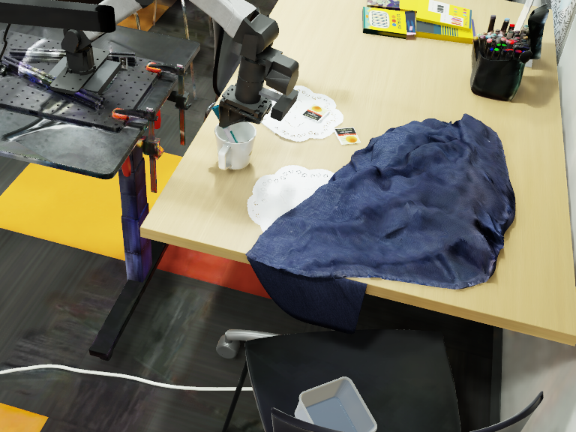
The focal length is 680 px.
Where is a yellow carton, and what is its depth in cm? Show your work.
Pixel: (428, 9)
Edges: (399, 5), (471, 20)
Span in pixels = √((471 − 399)² + (20 − 5)²) = 74 px
True span ≈ 23.8 cm
Depth = focal length × true span / span in pixels = 680 × 23.8 / 74 = 218.7 cm
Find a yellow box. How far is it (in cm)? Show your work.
Pixel: (398, 28)
Edges: (362, 21), (415, 25)
Span in pixels = √((415 − 362)² + (25 − 21)²) = 53 px
True span ≈ 17.1 cm
Depth = focal length × true span / span in pixels = 680 × 17.1 / 53 = 219.4 cm
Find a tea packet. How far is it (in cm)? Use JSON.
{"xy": [313, 110], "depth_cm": 180.0}
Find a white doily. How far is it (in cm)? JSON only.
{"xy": [274, 211], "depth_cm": 150.9}
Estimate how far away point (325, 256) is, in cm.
140.8
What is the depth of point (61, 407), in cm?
192.2
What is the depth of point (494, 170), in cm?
158.7
